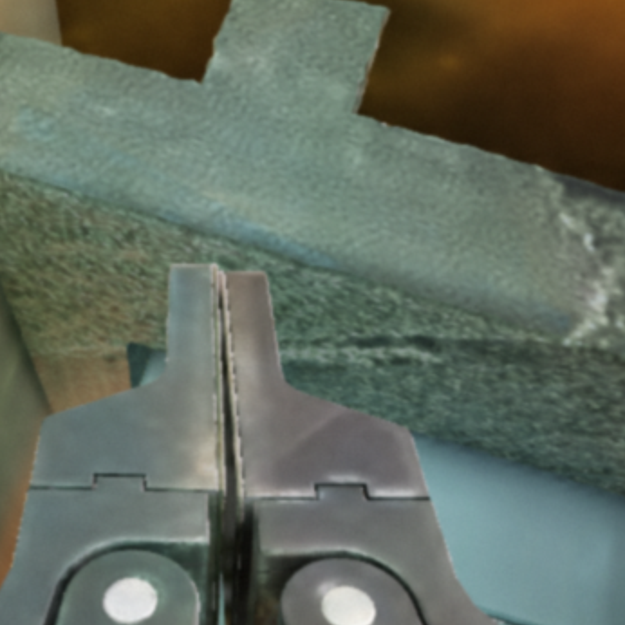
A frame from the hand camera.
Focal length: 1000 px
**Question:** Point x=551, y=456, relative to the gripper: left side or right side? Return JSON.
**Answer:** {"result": "right"}

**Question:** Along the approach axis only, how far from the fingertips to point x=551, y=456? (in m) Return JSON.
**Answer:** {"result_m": 0.122}

